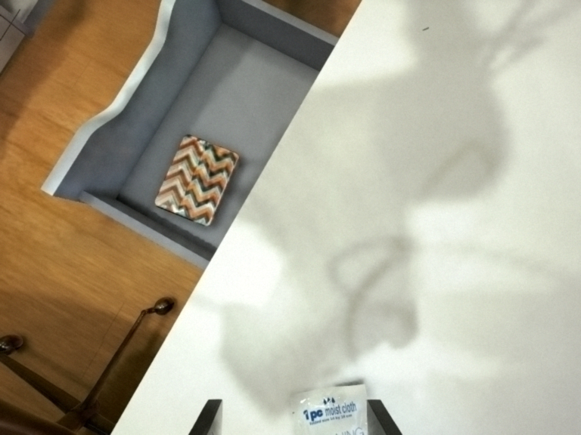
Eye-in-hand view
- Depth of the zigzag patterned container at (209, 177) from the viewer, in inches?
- 14.8 in
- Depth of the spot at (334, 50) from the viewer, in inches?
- 10.0 in
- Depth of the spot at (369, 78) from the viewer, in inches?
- 9.9 in
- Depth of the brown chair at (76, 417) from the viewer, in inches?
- 30.7 in
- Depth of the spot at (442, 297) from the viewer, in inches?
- 9.1 in
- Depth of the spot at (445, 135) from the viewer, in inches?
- 9.6 in
